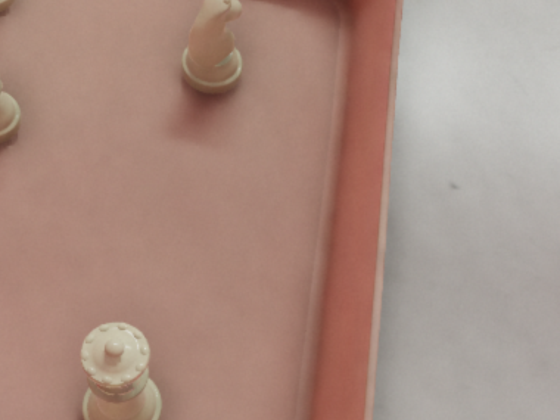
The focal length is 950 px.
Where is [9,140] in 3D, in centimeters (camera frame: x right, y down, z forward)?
(-7.0, -1.8, 25.6)

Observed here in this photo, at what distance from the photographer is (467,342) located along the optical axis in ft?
0.804

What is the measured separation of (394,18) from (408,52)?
0.049 m

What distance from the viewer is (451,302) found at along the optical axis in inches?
9.84

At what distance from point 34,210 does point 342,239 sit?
0.258ft

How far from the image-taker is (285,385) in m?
0.232

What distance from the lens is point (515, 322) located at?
249mm

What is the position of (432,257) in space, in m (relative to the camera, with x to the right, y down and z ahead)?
(0.041, 0.013, 0.256)

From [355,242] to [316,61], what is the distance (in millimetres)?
69

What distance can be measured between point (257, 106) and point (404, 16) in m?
0.059

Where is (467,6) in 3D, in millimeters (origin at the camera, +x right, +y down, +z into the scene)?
(59, -64, 299)

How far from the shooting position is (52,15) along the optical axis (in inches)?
10.87

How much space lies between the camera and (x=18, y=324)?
23.2 cm

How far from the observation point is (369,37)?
0.885 feet

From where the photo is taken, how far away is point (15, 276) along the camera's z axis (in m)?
0.238

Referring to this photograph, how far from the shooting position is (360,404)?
197 millimetres

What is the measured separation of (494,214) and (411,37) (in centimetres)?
6.3

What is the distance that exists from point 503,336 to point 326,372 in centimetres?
5.2
